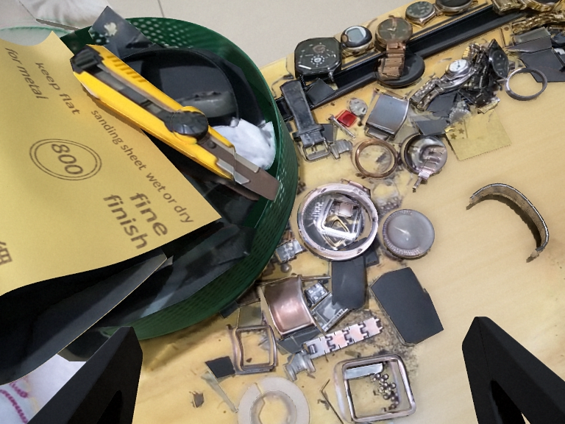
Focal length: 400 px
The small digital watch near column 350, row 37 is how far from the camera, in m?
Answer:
roughly 0.383 m
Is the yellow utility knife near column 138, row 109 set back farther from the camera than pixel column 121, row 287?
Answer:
yes
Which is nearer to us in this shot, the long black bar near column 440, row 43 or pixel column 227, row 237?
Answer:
pixel column 227, row 237
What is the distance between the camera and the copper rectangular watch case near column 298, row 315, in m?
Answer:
roughly 0.299 m
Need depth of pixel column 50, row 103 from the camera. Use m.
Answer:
roughly 0.287 m
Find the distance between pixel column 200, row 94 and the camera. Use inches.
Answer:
roughly 13.2 in
